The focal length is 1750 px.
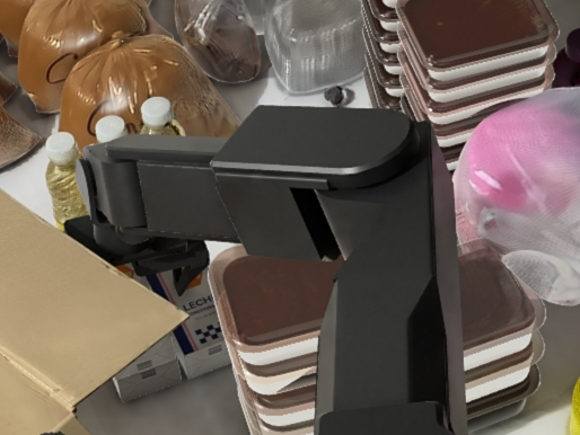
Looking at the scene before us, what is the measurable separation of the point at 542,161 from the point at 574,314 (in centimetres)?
18.1

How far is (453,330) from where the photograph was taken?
119.5 cm

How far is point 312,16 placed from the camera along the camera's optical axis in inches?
76.17

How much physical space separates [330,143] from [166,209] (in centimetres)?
19.1

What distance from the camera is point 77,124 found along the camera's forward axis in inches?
73.12

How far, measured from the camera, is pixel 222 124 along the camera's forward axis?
189.9cm

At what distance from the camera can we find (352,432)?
1.061 metres

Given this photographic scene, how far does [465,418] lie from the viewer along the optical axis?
1.152 metres

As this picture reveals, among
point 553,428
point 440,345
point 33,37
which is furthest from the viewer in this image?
point 33,37

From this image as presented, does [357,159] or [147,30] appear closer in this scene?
[357,159]

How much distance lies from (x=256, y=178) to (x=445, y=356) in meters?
0.263

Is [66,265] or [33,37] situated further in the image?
[33,37]

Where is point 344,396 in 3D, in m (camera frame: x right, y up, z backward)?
(0.035, -0.114, -1.119)

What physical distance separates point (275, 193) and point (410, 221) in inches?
5.47

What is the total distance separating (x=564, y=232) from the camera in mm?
1605

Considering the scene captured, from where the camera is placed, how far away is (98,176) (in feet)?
4.967

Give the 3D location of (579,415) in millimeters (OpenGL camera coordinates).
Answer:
(262, -179, -1584)

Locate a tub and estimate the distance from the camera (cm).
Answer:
[460,6], 168.4 cm
